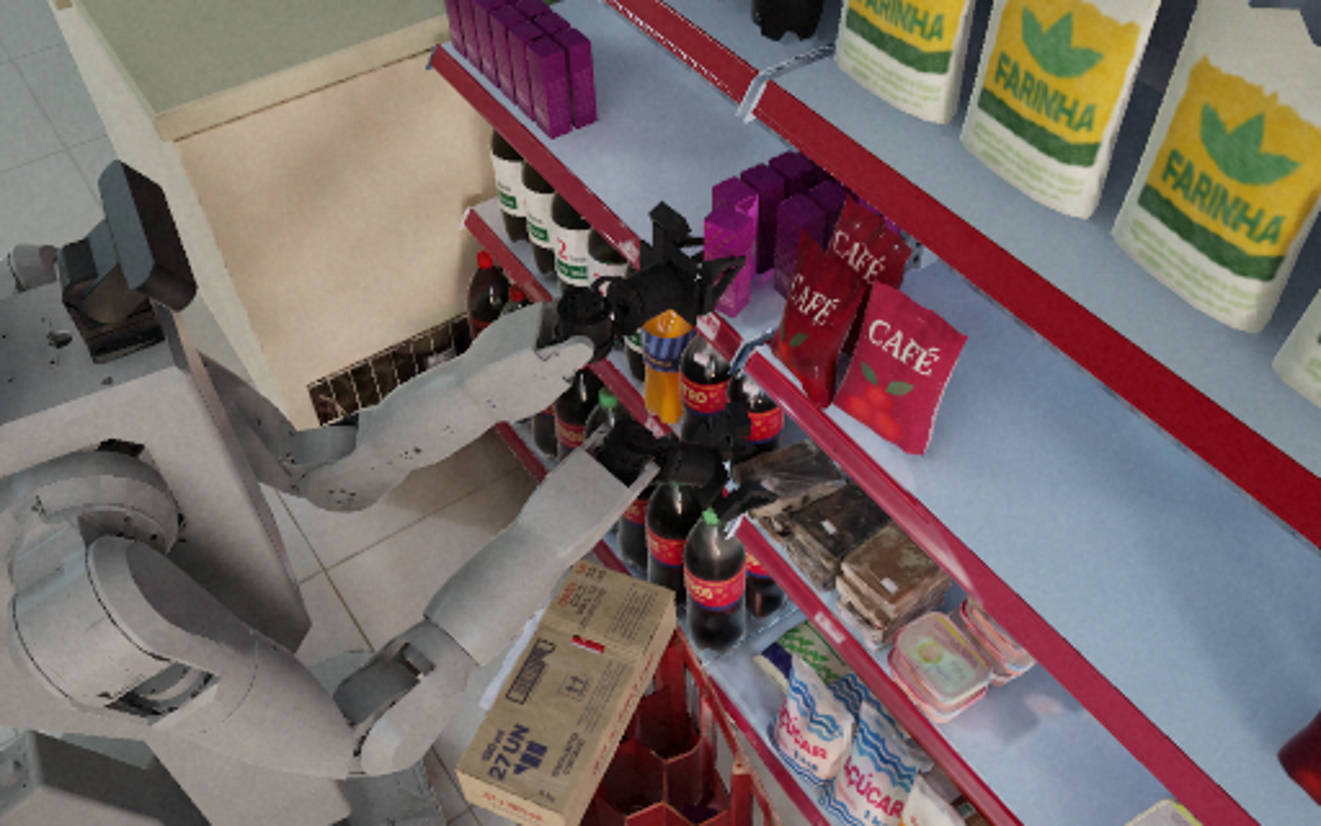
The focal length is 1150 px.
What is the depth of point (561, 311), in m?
1.284
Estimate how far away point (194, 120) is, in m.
1.812
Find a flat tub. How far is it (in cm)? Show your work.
Pixel: (945, 674)
Edges: (911, 622), (971, 694)
Apparent size = √((971 - 911)² + (694 - 622)²) = 94 px
Physical size ≈ 11.5 cm
Distance = focal length × physical size / apparent size = 1150 × 11.5 / 94 = 140.7 cm
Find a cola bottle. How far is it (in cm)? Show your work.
Pixel: (726, 607)
Edges: (686, 585), (745, 585)
Apparent size = 745 - 686 = 59 px
Physical size ≈ 9.3 cm
Distance = focal length × physical size / apparent size = 1150 × 9.3 / 59 = 181.3 cm
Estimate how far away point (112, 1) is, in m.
2.019
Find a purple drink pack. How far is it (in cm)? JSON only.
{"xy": [723, 243], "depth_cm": 136.9}
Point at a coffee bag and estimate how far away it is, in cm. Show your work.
Pixel: (904, 334)
Edges: (854, 353), (946, 387)
Apparent size = √((946 - 854)² + (387 - 353)²) = 98 px
Physical size ≈ 11.0 cm
Distance = focal length × physical size / apparent size = 1150 × 11.0 / 98 = 129.1 cm
